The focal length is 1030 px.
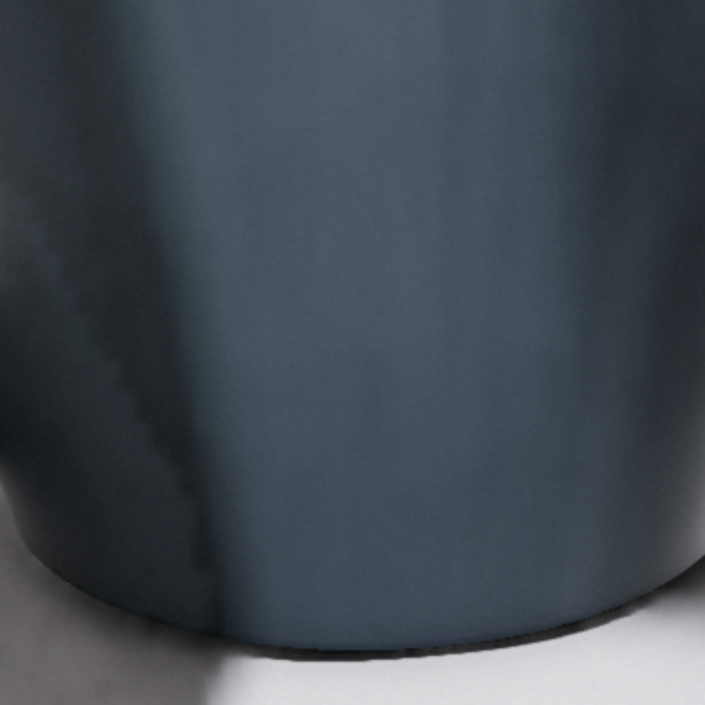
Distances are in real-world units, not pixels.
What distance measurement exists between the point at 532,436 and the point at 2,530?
13.3cm

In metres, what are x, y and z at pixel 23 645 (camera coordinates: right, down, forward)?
(-0.063, 0.056, 0.200)

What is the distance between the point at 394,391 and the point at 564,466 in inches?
1.38

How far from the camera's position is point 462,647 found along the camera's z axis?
0.629 feet

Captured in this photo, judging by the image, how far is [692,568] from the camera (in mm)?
216

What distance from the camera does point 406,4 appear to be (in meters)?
0.137

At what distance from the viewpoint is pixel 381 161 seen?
0.480ft

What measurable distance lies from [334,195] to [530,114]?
0.030 meters

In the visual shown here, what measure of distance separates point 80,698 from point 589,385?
0.104 m

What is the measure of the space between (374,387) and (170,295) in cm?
3.4

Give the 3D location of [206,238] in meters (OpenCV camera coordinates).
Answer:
(-0.021, -0.017, 0.155)

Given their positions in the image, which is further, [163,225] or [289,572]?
[289,572]

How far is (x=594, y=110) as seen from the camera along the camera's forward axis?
14.7 cm

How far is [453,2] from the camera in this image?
0.137 metres

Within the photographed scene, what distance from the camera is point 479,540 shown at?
178mm

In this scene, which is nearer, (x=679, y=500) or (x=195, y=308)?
(x=195, y=308)

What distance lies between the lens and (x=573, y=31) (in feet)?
0.464

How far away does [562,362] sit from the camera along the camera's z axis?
16.5 cm

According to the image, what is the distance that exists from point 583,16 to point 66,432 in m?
0.111

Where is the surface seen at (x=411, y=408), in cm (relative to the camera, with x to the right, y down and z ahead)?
(1.0, 0.9, 16.4)
